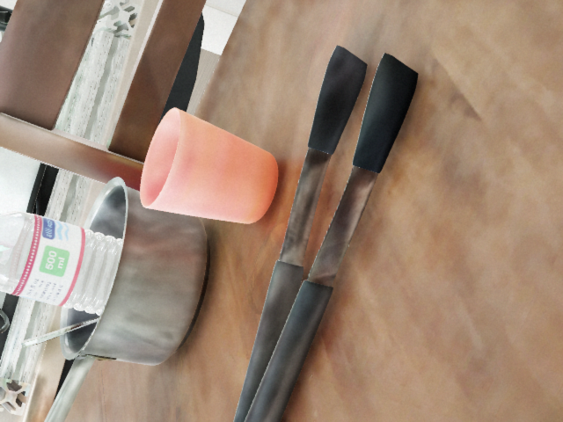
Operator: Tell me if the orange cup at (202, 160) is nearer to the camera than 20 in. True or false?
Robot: false
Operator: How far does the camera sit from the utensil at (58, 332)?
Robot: 37.7 in
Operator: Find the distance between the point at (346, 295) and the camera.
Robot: 27.1 in
